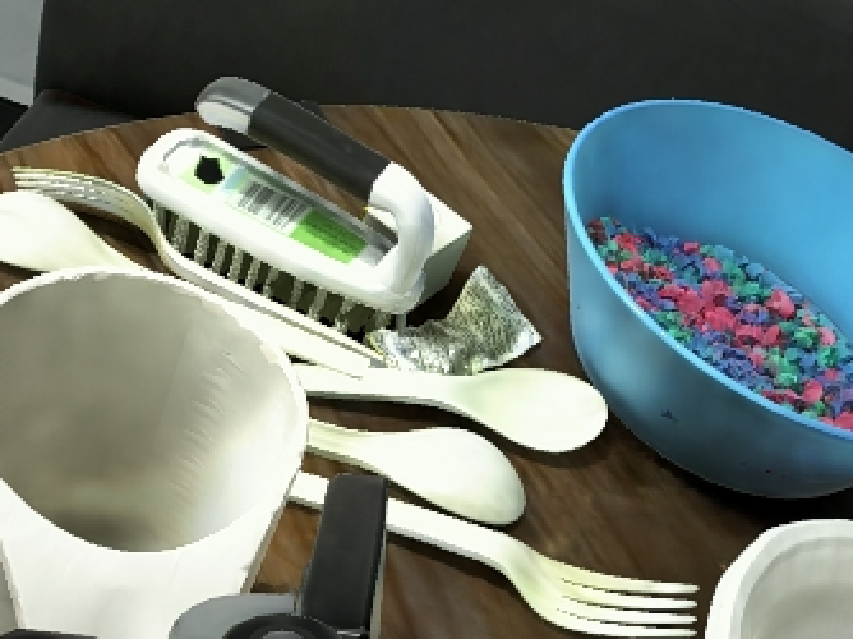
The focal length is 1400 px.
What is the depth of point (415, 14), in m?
1.540
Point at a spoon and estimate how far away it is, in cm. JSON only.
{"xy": [476, 474], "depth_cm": 44.2}
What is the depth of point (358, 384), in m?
0.461
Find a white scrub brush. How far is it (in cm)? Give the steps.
Pixel: (233, 210)
Edge pixels: (158, 139), (423, 272)
Size in the image = sqrt((423 - 158)^2 + (272 - 139)^2) = 297 px
Actual size: about 10.6 cm
Distance from the camera = focal length * actual size / size in the image = 1400 * 10.6 / 297 = 50.0 cm
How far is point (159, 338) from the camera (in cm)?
34.0
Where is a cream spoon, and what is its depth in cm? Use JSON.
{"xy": [60, 238], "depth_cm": 46.6}
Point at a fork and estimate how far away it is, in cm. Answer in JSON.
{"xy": [111, 198], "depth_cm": 48.4}
